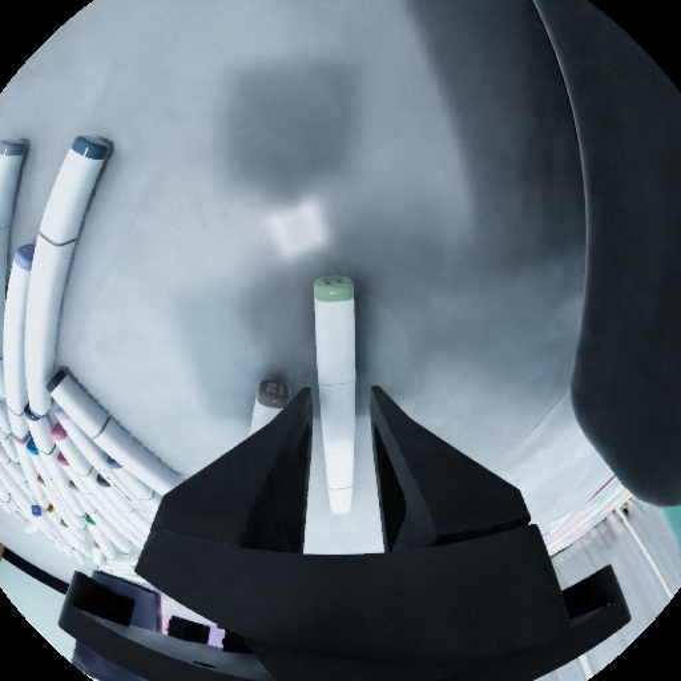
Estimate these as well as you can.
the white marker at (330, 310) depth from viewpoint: 0.09m
